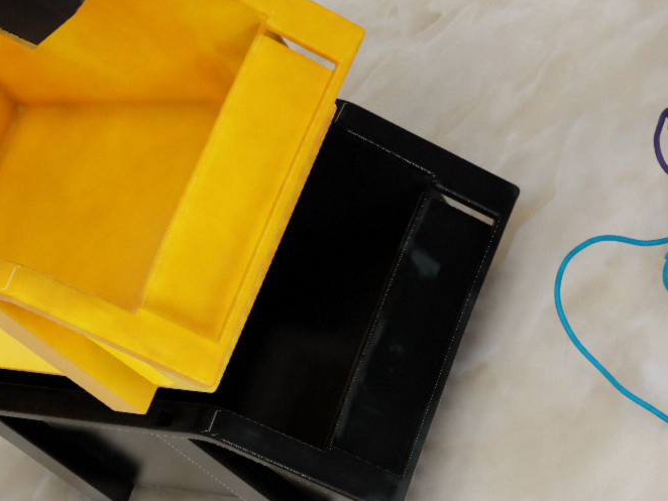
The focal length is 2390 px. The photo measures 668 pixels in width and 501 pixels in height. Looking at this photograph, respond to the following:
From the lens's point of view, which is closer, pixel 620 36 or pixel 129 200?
pixel 129 200

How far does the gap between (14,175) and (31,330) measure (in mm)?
142

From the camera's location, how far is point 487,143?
2.743 feet

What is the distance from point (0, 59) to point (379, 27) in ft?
0.529

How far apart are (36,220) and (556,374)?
7.07 inches

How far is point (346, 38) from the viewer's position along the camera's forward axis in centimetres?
70.8

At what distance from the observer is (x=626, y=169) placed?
0.794 m

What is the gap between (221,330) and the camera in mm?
676

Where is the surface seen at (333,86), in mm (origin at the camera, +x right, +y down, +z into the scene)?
(0, -48, 703)

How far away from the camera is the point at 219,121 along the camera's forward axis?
2.280ft

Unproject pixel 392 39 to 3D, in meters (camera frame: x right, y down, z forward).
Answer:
(0.022, -0.079, 0.892)

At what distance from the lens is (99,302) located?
2.184ft

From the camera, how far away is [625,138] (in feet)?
2.630

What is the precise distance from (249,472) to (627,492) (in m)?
0.119

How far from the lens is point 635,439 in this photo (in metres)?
0.734

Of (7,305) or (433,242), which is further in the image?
(433,242)

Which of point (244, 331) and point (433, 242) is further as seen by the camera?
point (244, 331)

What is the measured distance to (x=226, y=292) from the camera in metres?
0.680

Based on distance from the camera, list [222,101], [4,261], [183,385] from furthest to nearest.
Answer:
[222,101] > [183,385] > [4,261]

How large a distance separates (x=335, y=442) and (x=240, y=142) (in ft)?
0.340

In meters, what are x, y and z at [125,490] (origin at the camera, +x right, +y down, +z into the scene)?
(-0.073, 0.084, 0.838)

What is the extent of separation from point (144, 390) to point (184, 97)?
0.358ft

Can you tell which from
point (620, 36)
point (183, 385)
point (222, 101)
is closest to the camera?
point (183, 385)
